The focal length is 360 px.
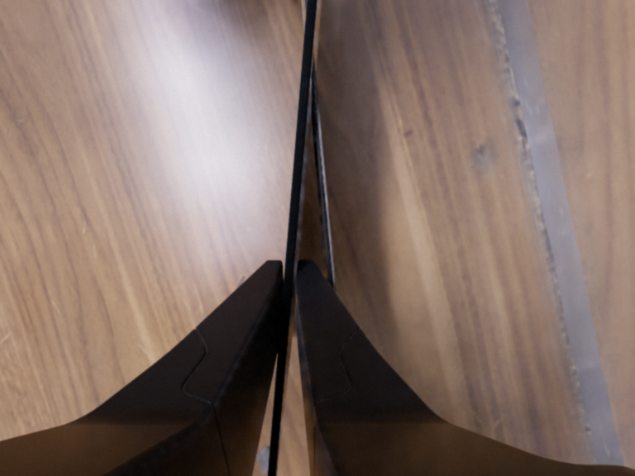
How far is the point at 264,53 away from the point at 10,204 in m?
0.171

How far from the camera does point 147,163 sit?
20.6 cm

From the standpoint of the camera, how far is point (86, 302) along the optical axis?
214mm

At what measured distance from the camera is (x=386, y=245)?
214mm

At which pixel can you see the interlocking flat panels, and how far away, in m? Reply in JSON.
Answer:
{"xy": [309, 15], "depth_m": 0.078}

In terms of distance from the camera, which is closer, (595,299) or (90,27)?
(90,27)

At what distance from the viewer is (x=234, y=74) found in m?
0.202

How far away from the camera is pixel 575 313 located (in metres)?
0.221

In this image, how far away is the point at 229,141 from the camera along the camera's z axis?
0.206m

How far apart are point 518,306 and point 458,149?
0.104 meters

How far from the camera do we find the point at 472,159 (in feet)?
0.689

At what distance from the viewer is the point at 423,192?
0.211 meters

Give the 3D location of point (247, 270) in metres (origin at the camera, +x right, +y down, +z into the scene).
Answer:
(-0.042, 0.020, 0.214)

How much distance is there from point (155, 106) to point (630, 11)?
10.89 inches

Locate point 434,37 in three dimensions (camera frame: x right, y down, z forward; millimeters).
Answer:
(67, -114, 202)

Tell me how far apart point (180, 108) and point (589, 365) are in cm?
29.5
